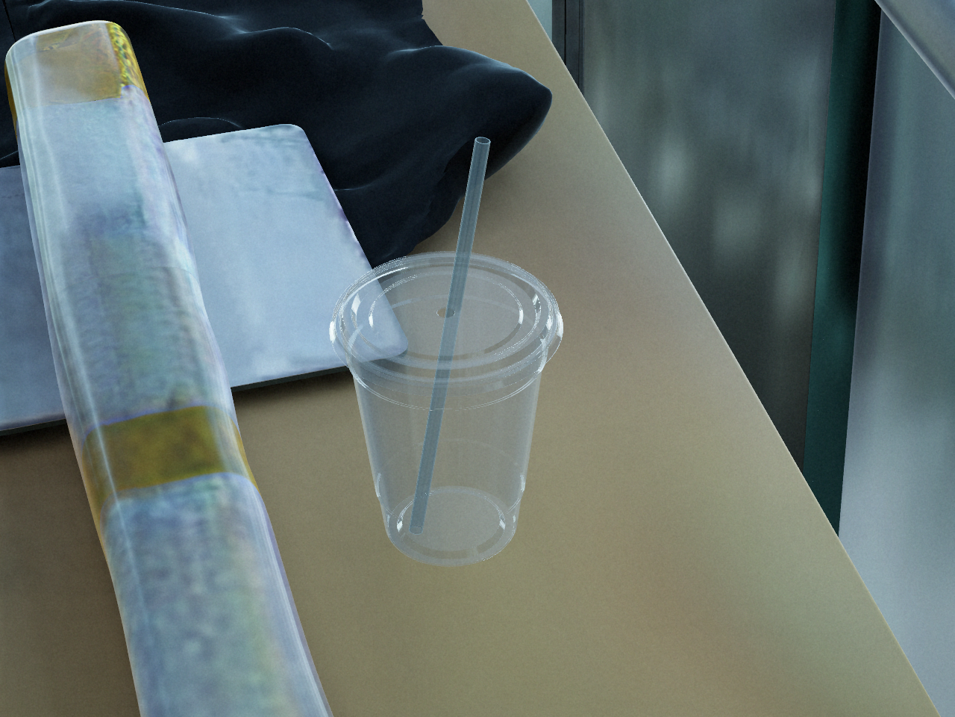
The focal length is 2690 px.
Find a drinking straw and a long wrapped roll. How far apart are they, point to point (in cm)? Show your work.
Drinking straw: at (462, 248), depth ~ 108.1 cm
Long wrapped roll: at (73, 113), depth ~ 129.9 cm
Difference across the image ~ 20.3 cm
Depth difference = 129.9 - 108.1 = 21.8 cm
Distance = sqrt(difference across the image**2 + depth difference**2) = sqrt(20.3**2 + 21.8**2) = 29.8 cm
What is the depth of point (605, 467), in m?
1.19
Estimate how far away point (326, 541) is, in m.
1.15
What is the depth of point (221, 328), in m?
1.26
